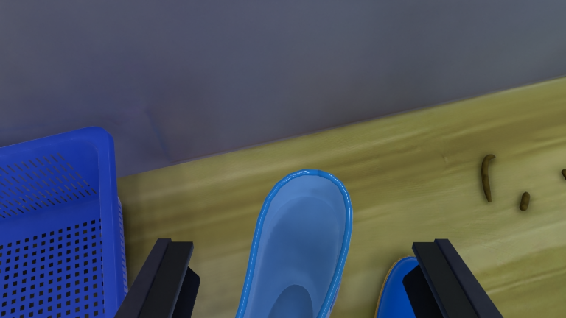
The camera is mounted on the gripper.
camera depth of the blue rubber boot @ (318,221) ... 146 mm
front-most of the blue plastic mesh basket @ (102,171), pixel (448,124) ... The blue plastic mesh basket @ (102,171)
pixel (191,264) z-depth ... 361 mm
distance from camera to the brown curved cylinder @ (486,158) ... 412 mm
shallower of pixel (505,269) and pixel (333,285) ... Pixel (333,285)
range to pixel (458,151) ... 425 mm
